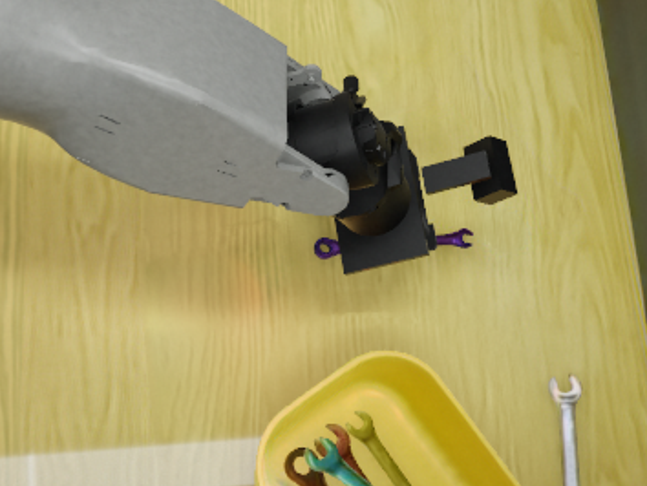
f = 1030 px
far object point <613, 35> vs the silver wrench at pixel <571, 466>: Point <613, 35>.
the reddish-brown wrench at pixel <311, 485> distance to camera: 78.3 centimetres.
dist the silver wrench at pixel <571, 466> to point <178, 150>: 45.0 centimetres.
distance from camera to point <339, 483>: 79.6 centimetres.
